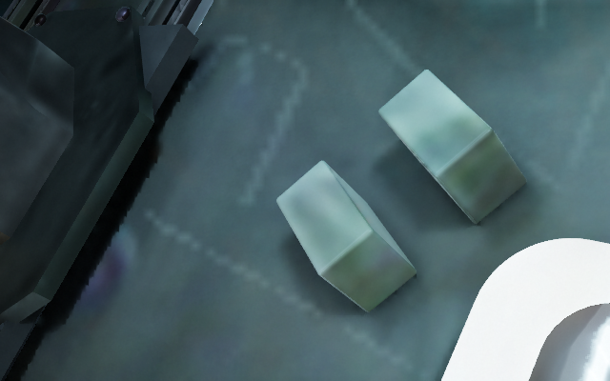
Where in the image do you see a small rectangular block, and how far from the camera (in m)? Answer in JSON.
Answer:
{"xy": [315, 218], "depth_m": 0.215}

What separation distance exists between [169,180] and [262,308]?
94mm

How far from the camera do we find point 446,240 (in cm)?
22.1

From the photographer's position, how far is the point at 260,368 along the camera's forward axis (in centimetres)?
23.7

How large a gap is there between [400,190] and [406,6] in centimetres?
8.8

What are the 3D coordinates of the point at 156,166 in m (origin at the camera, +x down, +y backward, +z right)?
(-0.011, -0.330, -0.068)

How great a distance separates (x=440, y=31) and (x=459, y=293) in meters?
0.11

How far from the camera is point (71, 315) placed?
0.31 m

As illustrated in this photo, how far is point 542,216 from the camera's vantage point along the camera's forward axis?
207 mm

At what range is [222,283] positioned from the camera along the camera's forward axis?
267 millimetres

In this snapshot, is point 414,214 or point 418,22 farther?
point 418,22

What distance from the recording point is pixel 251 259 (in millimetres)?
265

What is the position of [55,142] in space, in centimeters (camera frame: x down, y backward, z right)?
(-2.1, -32.0, -11.0)

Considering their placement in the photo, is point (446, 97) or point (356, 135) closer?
point (446, 97)

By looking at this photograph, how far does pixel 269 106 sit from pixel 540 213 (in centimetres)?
13.5

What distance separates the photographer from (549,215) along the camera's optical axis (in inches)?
8.11

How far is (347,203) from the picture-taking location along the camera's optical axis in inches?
8.31

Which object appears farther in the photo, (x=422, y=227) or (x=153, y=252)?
(x=153, y=252)
